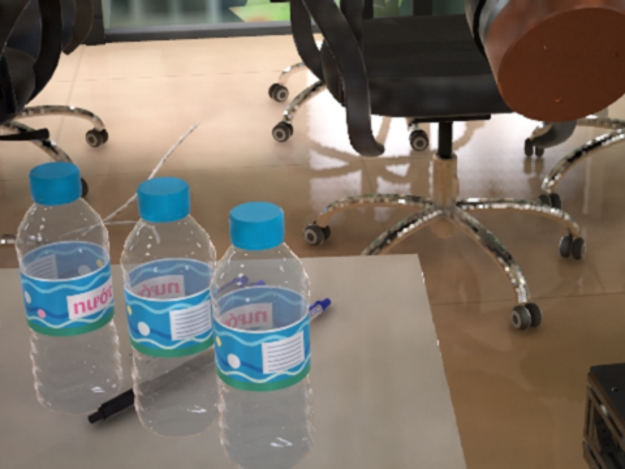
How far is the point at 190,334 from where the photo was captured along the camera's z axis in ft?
2.562

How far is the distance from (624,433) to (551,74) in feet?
2.138

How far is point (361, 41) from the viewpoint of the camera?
2.368 m

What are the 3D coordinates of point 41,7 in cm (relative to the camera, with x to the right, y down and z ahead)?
(-51.8, -43.4, 246.7)

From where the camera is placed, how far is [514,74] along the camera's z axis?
1013mm

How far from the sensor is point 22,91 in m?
2.334

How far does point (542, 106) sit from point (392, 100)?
131.8cm

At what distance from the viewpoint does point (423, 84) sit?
2.359m

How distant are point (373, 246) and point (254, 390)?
1.805 meters

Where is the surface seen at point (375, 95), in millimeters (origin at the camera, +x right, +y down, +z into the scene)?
(116, -254, 2365)

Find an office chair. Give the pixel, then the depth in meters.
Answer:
[445, 64], 2.383 meters

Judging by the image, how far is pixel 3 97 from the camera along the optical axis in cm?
225.7

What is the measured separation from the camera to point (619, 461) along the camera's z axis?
1.612 metres

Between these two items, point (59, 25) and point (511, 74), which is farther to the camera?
point (59, 25)

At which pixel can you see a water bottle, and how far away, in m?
(248, 362), 0.738 m

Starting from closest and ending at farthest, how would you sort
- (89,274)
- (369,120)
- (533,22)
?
(89,274) → (533,22) → (369,120)

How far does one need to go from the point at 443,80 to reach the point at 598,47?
1377 millimetres

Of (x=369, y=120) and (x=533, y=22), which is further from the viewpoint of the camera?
(x=369, y=120)

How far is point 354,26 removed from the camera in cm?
236.1
